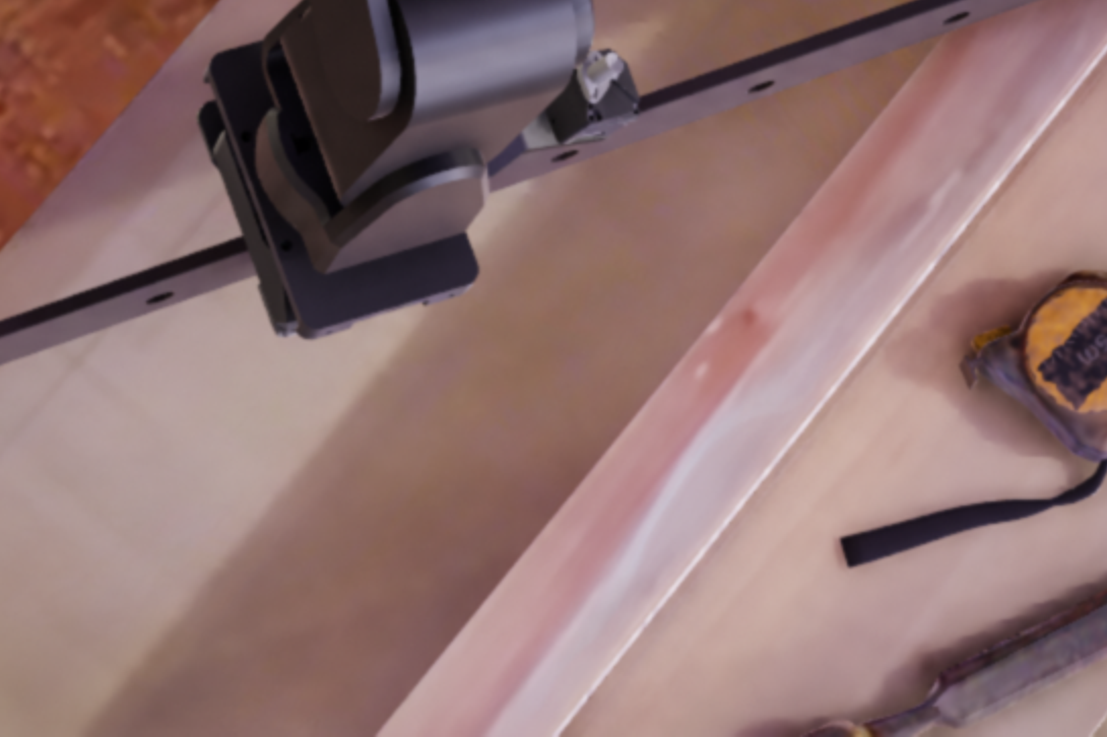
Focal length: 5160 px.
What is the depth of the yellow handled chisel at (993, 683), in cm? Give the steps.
True size: about 2.3 cm
Endpoints: (979, 654), (1005, 708)
Apparent size = sqrt((1005 - 979)^2 + (708 - 654)^2) = 60 px
Distance from the camera = focal length * true size / apparent size = 5160 * 2.3 / 60 = 197.8 cm
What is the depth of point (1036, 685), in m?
1.89
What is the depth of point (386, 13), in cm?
158.7
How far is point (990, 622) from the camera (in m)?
1.90
